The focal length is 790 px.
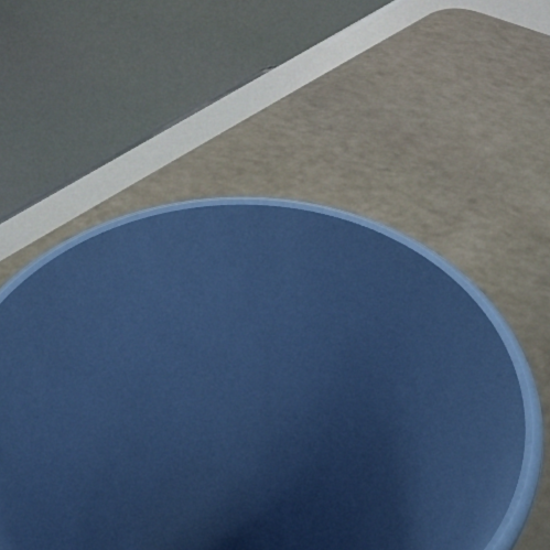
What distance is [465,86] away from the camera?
15.40 inches

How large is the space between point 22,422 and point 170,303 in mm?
34

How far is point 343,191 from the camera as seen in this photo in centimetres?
32.6

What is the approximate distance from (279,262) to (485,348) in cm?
4.1

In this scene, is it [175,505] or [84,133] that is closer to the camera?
[175,505]

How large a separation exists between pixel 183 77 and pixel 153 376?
195.1 cm

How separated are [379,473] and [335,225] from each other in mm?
53

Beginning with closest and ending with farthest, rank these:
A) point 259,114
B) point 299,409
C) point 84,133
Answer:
point 299,409 → point 259,114 → point 84,133

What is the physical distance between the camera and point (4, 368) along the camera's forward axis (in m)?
0.119

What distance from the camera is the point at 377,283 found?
0.135m

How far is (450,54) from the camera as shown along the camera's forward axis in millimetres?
416

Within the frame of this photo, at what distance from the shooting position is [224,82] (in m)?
2.003

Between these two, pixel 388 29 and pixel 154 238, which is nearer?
pixel 154 238

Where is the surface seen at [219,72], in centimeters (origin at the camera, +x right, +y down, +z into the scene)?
(-14.3, -52.5, 204.2)

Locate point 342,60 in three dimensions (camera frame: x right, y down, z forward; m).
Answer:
(0.043, -0.138, 0.507)

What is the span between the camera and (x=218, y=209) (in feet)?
0.443

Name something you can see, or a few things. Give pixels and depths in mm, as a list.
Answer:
- blue cup (130, 400): 151 mm

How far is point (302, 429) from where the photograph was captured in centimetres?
16.4
